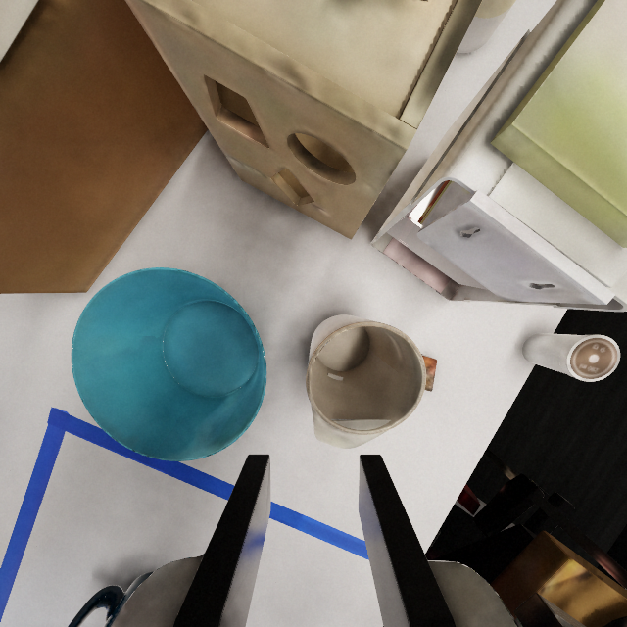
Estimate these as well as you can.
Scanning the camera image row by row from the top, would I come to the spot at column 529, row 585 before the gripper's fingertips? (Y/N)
N
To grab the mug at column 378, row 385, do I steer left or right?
right
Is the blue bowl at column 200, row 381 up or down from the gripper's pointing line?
down
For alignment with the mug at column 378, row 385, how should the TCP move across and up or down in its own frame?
6.0 centimetres to the right and 1.5 centimetres down
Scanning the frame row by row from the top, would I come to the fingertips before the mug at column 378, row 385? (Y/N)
N
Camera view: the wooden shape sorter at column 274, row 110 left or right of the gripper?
left
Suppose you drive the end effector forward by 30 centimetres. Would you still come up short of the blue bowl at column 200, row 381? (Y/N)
N
